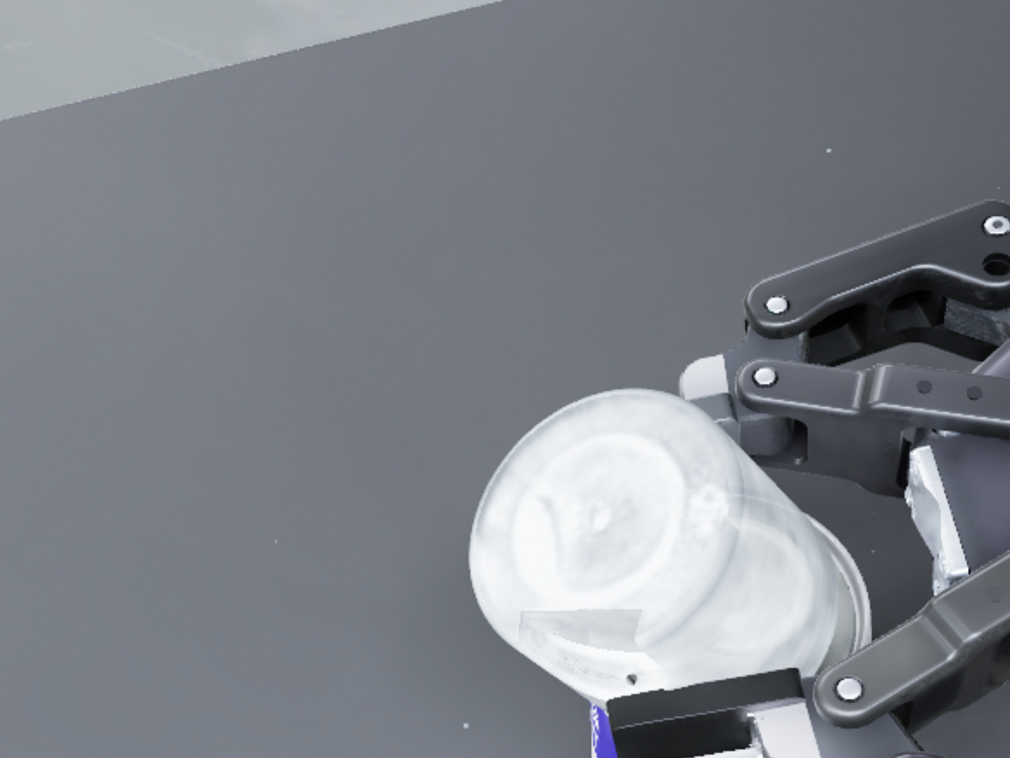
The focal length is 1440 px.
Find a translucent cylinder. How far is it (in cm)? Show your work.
Location: (581, 577)
Opposite edges: (551, 673), (757, 467)
Size in the image = √((757 − 551)² + (673 − 467)²) = 291 px
Real size ≈ 5.6 cm
Distance = focal length × real size ÷ size in the image = 1440 × 5.6 ÷ 291 = 27.7 cm
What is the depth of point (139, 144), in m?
0.635
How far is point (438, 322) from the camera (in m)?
0.563
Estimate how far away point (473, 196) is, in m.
0.591
